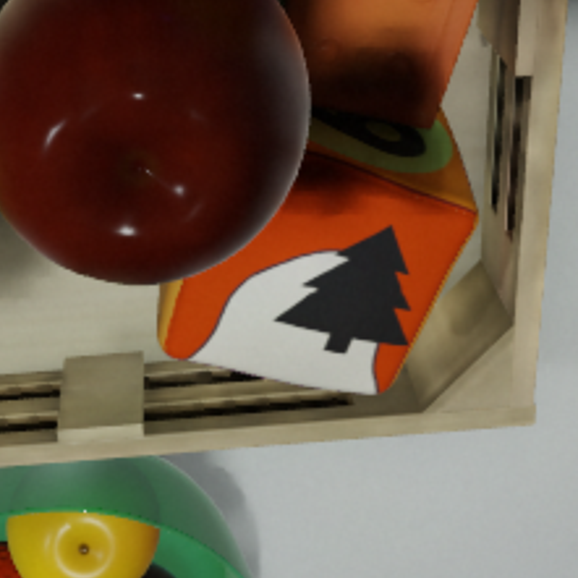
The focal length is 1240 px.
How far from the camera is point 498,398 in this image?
1.439 ft

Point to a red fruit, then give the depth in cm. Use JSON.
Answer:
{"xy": [132, 119], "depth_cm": 24.5}

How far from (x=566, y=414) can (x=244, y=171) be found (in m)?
0.293

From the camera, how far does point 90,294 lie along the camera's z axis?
1.498ft

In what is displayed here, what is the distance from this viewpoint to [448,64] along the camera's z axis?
1.218 feet

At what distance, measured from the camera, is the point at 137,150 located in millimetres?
253

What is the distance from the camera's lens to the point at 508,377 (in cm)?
43.5

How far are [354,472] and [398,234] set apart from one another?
0.182 m

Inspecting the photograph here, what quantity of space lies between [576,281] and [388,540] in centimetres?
14.0

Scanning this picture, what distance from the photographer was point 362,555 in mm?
539

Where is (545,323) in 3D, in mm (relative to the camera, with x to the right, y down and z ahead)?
(98, 14, 490)

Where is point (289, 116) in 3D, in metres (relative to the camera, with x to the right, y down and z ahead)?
(0.000, -0.036, 0.263)

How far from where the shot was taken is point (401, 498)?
52.5 cm

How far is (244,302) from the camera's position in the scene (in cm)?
37.2
